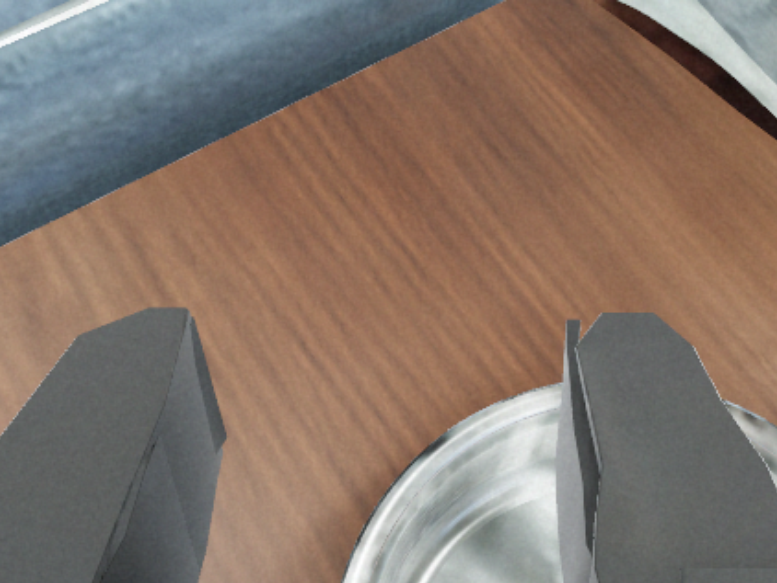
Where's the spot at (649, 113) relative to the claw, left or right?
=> right
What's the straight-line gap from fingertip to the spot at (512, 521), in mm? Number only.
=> 97
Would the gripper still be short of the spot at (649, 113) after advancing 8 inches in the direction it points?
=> Nope.
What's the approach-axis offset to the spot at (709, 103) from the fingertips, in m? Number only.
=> 0.141
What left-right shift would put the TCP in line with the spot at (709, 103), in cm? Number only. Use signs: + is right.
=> +7.1
